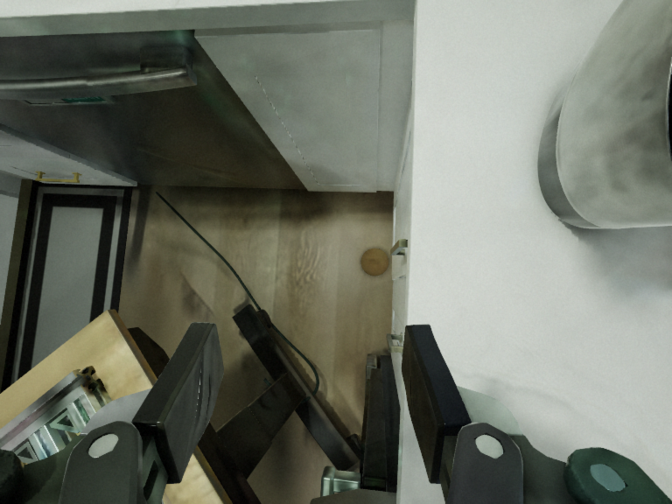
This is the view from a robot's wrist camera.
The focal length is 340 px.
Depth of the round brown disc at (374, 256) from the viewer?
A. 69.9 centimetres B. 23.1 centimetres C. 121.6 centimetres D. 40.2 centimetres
C. 121.6 centimetres
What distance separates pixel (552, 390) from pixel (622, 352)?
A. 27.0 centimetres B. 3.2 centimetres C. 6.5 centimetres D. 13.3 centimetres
C. 6.5 centimetres
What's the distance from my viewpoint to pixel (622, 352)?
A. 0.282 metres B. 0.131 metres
A. 0.282 metres
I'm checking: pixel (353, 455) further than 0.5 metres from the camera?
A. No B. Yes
B. Yes
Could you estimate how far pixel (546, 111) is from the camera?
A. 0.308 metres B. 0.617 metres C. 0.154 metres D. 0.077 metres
A. 0.308 metres
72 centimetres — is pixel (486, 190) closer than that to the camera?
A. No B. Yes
B. Yes
